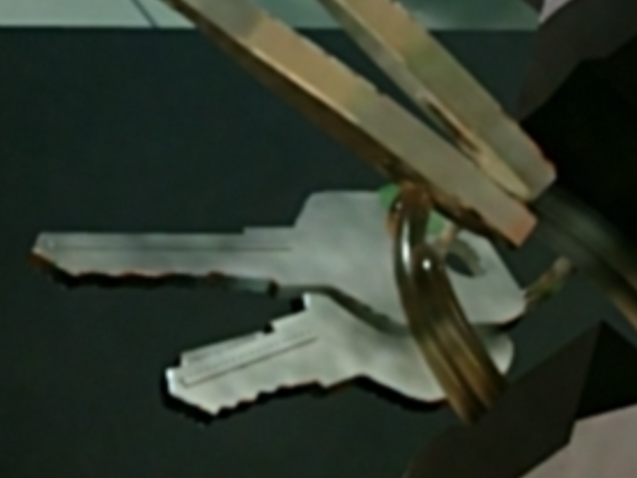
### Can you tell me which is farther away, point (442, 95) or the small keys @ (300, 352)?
the small keys @ (300, 352)

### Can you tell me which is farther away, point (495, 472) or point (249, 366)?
point (249, 366)

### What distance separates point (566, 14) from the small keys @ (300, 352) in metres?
0.233 m

